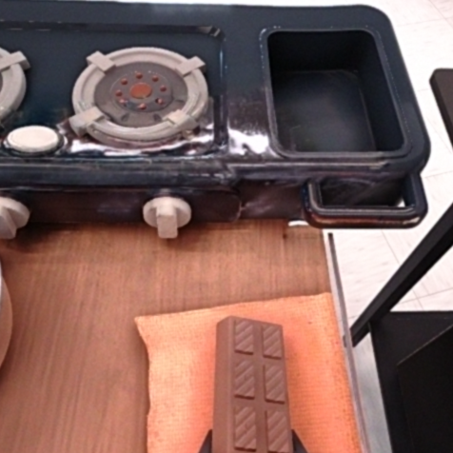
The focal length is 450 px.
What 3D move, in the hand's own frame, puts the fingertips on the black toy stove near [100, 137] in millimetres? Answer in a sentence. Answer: Move 83 mm left, 143 mm up and 58 mm forward.
